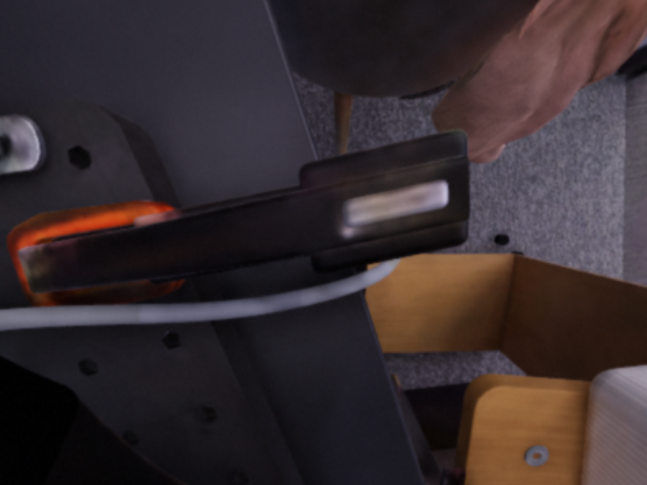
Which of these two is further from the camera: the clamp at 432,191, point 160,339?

Point 160,339, by depth.

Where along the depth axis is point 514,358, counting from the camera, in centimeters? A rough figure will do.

It's 78 centimeters away.

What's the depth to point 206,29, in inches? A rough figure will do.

Maybe 3 inches.

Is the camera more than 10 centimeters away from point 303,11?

Yes.

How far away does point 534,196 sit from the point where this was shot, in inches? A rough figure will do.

About 33 inches from the camera.

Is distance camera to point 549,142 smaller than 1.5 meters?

Yes.

